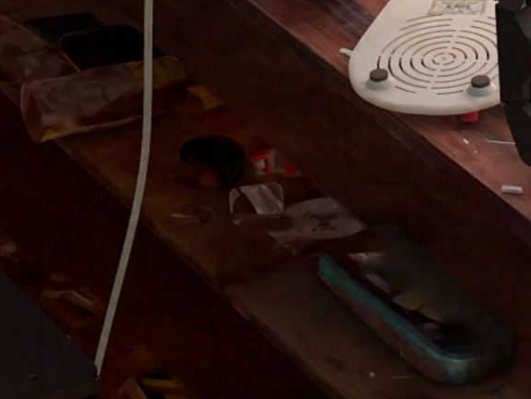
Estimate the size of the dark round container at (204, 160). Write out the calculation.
Physical size ≈ 7.0 cm
Edges: (179, 160), (246, 160)
Apparent size = 246 - 179 = 67 px
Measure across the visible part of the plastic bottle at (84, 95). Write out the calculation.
Physical size ≈ 6.5 cm
Edges: (79, 71), (91, 130)
Apparent size = sqrt((91 - 79)^2 + (130 - 71)^2) = 60 px
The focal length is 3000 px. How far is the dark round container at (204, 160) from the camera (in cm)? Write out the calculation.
Depth = focal length * physical size / apparent size = 3000 * 7.0 / 67 = 313.4 cm
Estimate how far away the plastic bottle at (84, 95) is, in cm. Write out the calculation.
Depth = focal length * physical size / apparent size = 3000 * 6.5 / 60 = 325.0 cm
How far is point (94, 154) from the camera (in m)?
3.221
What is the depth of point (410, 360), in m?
2.903
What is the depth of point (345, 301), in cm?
299.0
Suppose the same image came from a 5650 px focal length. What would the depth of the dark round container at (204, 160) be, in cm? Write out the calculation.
Depth = focal length * physical size / apparent size = 5650 * 7.0 / 67 = 590.3 cm
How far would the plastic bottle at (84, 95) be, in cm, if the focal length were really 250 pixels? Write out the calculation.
Depth = focal length * physical size / apparent size = 250 * 6.5 / 60 = 27.1 cm
